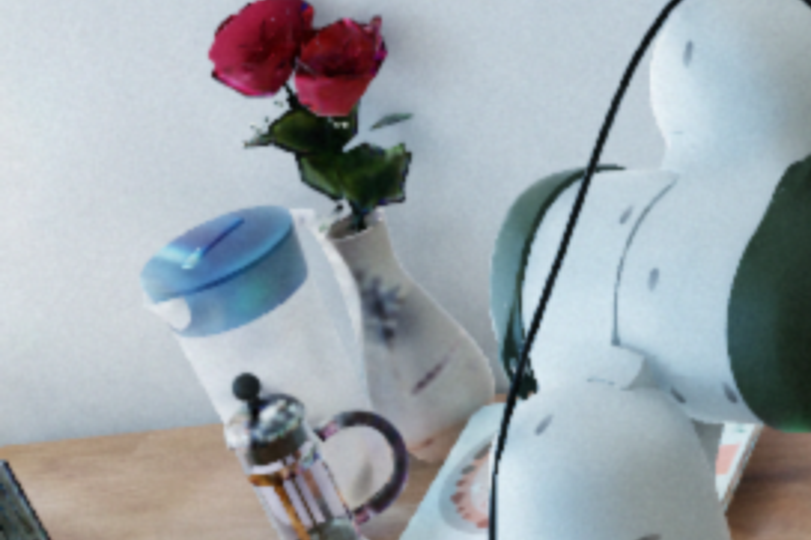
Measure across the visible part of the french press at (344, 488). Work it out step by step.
True span ~ 12.2 cm
Edges: (271, 524), (408, 459)
Span in the image = sqrt((408 - 271)**2 + (524 - 459)**2) = 152 px
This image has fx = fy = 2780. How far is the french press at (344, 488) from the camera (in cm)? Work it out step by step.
Distance = focal length * true span / span in the image = 2780 * 12.2 / 152 = 223.1 cm
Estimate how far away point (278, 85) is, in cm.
219.8
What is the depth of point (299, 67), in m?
2.153
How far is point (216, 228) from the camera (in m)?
2.261
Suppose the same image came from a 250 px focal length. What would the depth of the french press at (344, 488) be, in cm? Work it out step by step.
Distance = focal length * true span / span in the image = 250 * 12.2 / 152 = 20.1 cm
